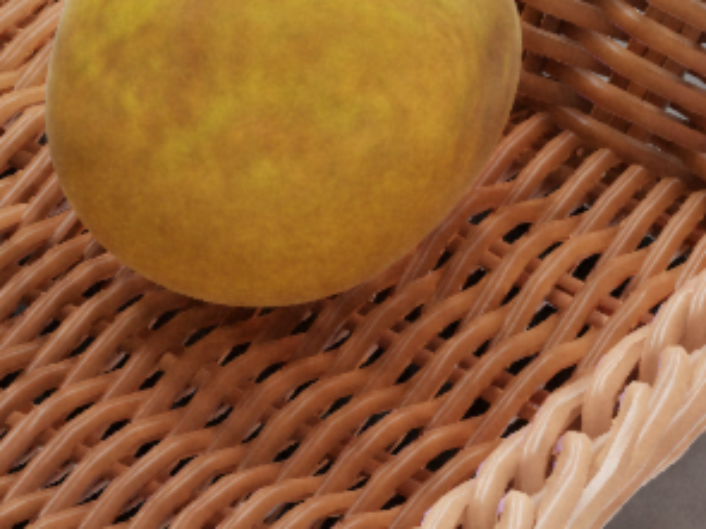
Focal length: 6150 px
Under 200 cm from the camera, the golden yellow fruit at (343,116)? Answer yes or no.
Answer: Yes
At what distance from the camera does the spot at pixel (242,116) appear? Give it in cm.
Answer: Relative to the camera, the spot at pixel (242,116) sits at a depth of 73.9 cm.
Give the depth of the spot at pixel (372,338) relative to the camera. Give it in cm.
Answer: In camera coordinates, the spot at pixel (372,338) has a depth of 77.1 cm.
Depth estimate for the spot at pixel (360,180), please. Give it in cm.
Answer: The picture puts the spot at pixel (360,180) at a depth of 74.2 cm.
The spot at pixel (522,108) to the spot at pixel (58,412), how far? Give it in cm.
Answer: The distance of the spot at pixel (522,108) from the spot at pixel (58,412) is about 9.4 cm.
